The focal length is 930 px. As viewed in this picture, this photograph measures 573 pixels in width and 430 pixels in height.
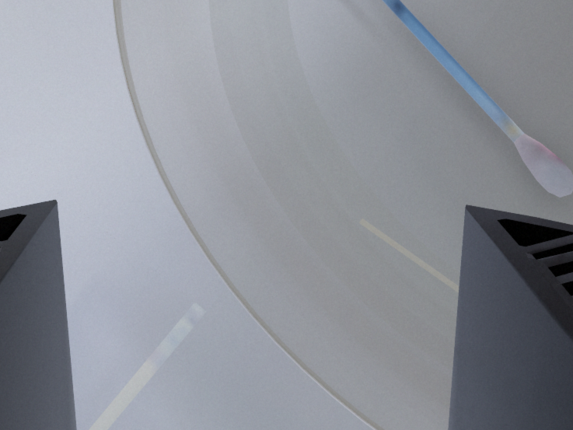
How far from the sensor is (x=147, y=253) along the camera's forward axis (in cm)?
17.6

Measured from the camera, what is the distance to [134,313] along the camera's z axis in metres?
0.172

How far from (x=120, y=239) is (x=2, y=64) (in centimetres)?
4.7

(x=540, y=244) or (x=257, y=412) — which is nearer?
(x=540, y=244)

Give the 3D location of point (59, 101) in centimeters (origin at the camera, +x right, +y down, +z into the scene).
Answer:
(-4.6, -2.3, 18.7)

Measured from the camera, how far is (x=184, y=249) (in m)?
0.177

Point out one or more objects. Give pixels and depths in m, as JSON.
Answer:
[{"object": "blue cotton swab", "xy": [544, 165], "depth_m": 0.172}]

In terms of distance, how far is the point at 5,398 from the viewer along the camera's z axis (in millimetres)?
55

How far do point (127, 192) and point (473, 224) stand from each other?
0.400ft

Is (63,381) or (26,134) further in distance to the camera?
(26,134)

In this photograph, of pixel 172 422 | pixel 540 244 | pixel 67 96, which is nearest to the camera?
pixel 540 244

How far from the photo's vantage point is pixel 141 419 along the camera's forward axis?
0.164 meters

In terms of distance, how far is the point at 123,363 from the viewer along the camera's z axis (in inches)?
6.62

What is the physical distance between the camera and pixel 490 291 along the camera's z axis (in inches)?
2.49

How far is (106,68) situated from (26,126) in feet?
0.068

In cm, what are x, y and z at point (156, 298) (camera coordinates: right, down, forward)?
(-2.4, 1.6, 17.3)

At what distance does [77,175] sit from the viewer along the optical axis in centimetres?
18.1

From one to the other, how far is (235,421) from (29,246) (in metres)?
0.111
